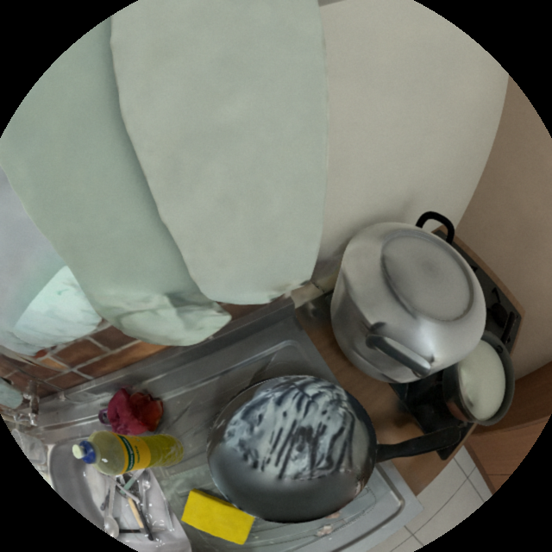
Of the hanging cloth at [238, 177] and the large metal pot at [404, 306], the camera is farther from the large metal pot.
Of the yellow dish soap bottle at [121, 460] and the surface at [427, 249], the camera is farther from the surface at [427, 249].
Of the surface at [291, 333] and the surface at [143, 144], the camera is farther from the surface at [291, 333].
